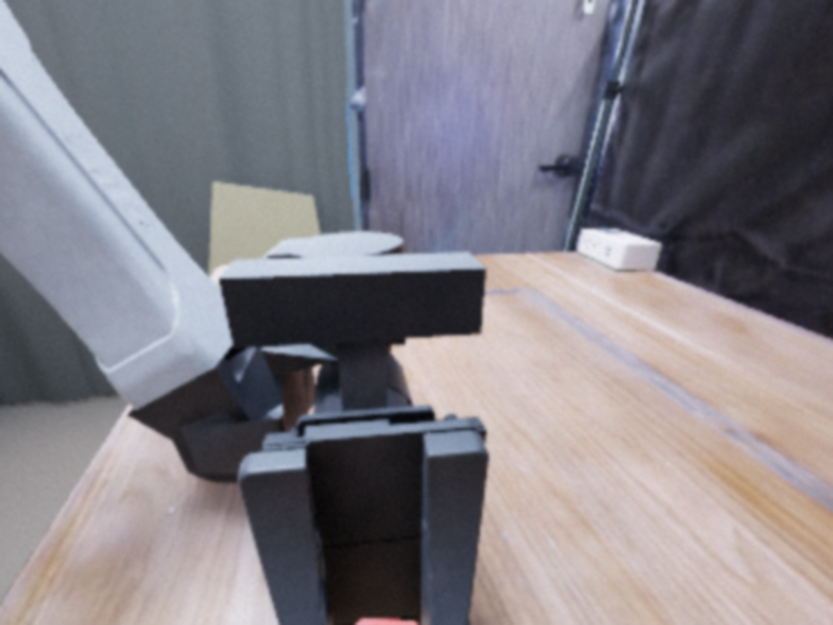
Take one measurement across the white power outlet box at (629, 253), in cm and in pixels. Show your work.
Physical span ≈ 14.5 cm
Opposite edges: (579, 239), (656, 262)
Apparent span = √((656 - 579)² + (262 - 239)²) = 80 px
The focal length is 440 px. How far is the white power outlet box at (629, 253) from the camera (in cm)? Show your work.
Distance from the camera = focal length · physical span / apparent span = 440 · 14.5 / 80 = 79.8 cm
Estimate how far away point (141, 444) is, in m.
0.32
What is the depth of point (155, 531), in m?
0.25
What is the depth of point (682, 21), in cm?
71.2
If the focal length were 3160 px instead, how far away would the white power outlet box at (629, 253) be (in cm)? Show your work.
Distance from the camera = focal length · physical span / apparent span = 3160 · 14.5 / 80 = 572.8 cm
